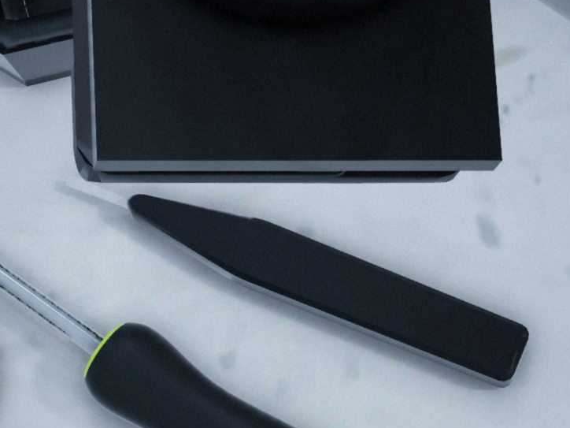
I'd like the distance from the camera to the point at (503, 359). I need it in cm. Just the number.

69

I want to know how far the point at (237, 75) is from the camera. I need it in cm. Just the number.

43

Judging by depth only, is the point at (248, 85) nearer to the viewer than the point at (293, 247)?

Yes

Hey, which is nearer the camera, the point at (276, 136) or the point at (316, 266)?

point at (276, 136)

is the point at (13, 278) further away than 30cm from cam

Yes

